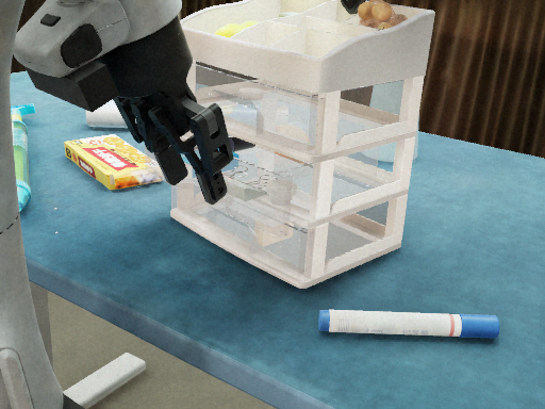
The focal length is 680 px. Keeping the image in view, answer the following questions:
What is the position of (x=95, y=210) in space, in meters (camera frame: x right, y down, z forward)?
(-0.201, 0.007, 0.769)

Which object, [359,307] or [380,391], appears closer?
[380,391]

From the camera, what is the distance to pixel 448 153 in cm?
102.8

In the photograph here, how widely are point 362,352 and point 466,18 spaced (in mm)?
1063

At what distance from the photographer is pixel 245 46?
60.1 centimetres

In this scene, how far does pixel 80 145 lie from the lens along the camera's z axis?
2.990ft

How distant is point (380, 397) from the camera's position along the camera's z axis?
48.6 cm

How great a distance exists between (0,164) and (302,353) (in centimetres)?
28.0

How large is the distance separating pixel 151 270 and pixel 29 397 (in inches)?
10.76

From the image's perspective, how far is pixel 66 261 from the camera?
652 mm

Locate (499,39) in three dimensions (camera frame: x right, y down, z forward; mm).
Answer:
(471, -341, 1407)

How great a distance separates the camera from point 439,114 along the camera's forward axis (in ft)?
4.82

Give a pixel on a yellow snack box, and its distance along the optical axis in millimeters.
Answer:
(110,152), 888 millimeters

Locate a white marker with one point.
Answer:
(333, 325)

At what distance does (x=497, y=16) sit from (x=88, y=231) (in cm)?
103.3

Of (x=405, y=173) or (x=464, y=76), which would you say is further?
(x=464, y=76)

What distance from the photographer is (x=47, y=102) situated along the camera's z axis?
1199 millimetres

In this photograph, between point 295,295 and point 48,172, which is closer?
point 295,295

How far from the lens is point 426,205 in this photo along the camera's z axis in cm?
83.2
